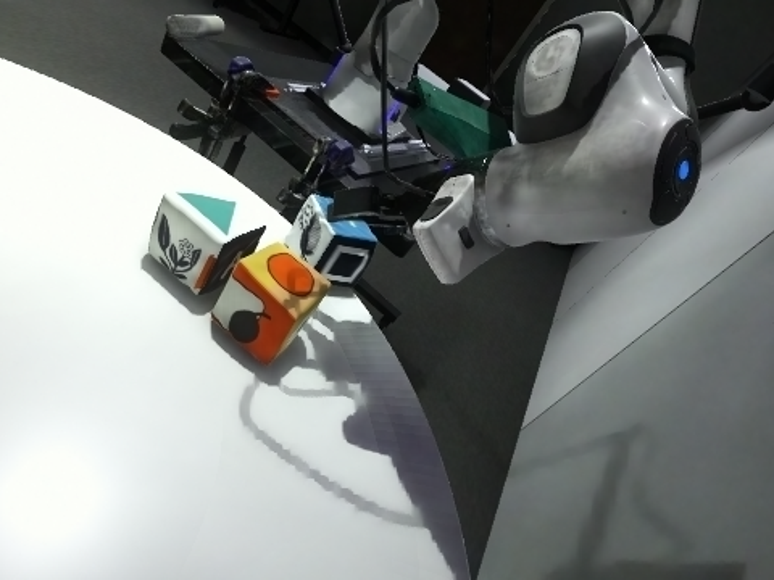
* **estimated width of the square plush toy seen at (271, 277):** 3.5 in.
